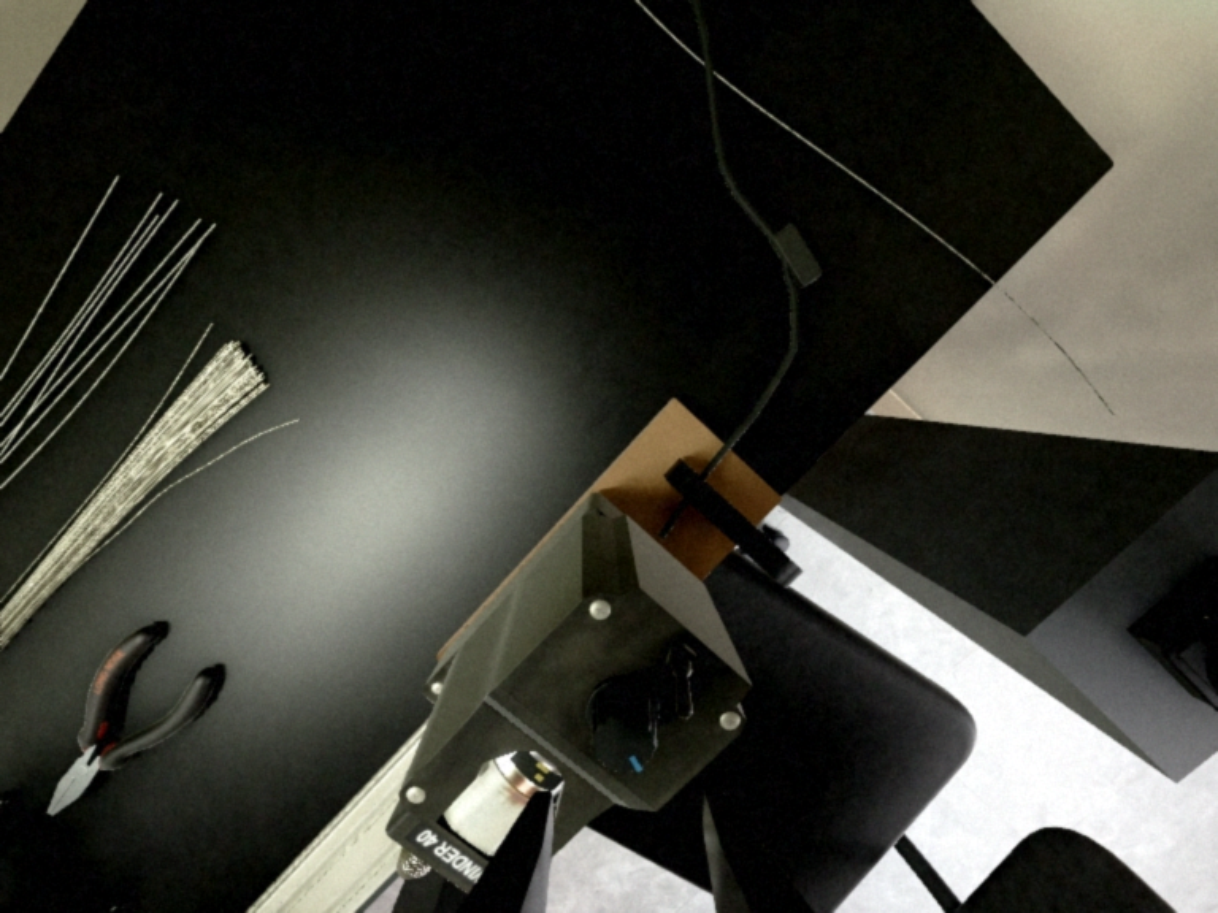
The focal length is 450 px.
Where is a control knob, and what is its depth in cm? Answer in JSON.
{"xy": [624, 707], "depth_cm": 12.0}
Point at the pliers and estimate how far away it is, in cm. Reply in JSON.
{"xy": [130, 645], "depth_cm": 23.4}
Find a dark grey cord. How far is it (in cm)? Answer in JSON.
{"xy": [762, 225], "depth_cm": 20.8}
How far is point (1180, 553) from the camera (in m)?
0.241
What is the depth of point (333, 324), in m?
0.219
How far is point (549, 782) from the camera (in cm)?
14.5
